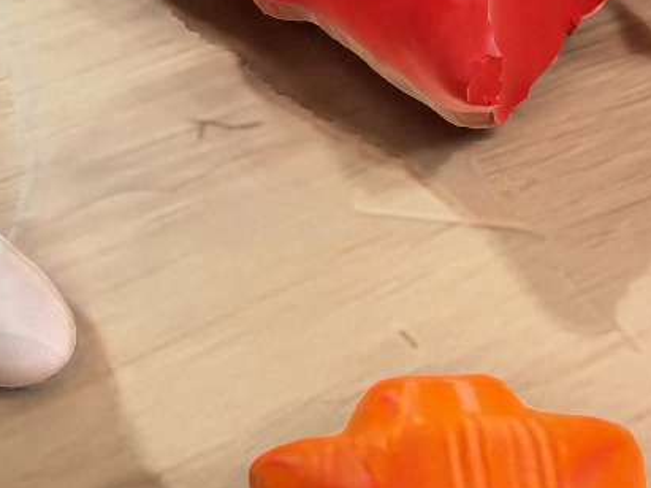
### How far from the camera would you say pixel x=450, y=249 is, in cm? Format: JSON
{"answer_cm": 22.8}

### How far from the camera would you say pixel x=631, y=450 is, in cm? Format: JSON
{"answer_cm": 16.3}

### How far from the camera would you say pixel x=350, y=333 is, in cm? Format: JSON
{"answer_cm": 22.0}

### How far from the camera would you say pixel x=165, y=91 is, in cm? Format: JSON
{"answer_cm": 25.6}

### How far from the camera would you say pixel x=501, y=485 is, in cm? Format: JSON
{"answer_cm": 15.7}

